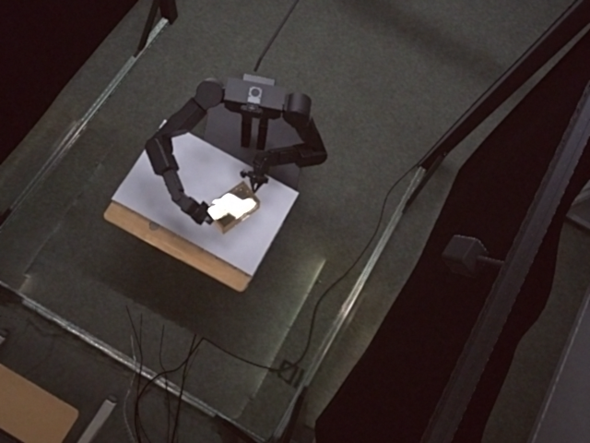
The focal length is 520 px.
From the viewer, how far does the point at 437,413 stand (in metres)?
1.106

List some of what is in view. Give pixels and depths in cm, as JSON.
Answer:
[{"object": "smoky clear storage box", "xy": [241, 195], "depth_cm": 255.8}]

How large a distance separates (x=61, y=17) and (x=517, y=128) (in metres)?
2.370

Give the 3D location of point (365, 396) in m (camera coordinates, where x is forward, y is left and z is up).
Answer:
(2.270, -0.307, -0.761)

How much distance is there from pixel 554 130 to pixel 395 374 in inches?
40.63

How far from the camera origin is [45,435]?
219.3 cm

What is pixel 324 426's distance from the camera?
8.348ft

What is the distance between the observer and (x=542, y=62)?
214.3 centimetres

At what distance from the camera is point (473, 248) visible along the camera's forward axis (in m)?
1.255

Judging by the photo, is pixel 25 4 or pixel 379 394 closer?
pixel 379 394

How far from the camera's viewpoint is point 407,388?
1.725 metres

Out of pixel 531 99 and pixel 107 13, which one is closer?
pixel 531 99

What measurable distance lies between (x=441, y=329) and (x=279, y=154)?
1.181m

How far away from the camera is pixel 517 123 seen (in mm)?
2402

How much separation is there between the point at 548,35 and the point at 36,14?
2.349 m

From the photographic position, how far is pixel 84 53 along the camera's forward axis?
3.211 meters

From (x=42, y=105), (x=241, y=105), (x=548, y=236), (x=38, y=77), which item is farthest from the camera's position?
(x=42, y=105)

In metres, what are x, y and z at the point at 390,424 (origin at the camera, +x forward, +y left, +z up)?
(1.741, -0.319, -0.676)
